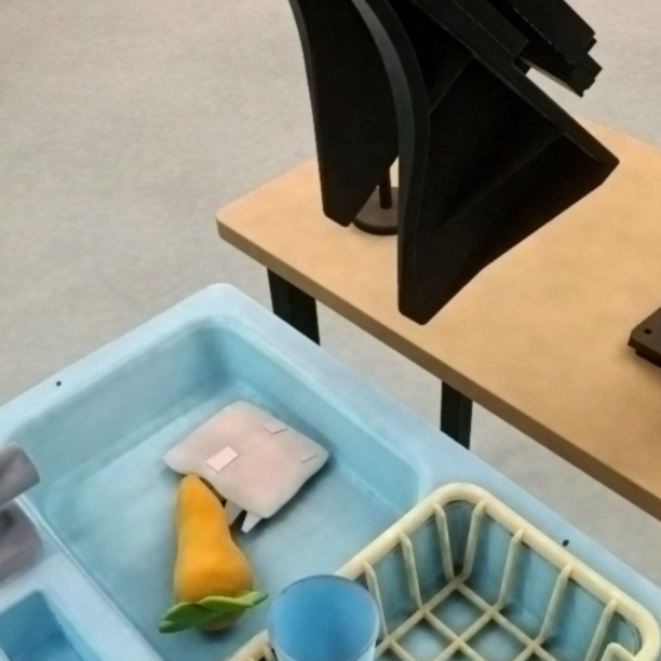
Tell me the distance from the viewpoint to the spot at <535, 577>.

452 mm

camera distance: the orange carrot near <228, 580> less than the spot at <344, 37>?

no

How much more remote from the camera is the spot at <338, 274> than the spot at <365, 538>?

283 mm

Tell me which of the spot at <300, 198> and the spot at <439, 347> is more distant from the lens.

the spot at <300, 198>

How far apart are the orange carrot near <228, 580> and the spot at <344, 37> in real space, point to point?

273 mm

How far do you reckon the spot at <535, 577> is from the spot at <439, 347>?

292 mm

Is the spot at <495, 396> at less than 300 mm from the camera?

no

